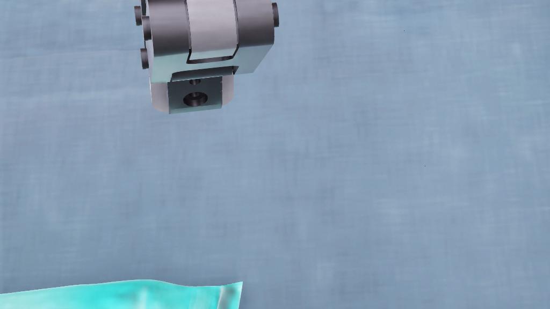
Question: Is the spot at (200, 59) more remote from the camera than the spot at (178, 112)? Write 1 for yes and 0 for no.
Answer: 0

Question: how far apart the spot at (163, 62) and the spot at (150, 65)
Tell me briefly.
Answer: Estimated: 0.020 meters.

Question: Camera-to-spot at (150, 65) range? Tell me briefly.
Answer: I'd estimate 0.309 meters.

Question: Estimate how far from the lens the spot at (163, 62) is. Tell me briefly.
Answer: Estimated at 0.289 meters.

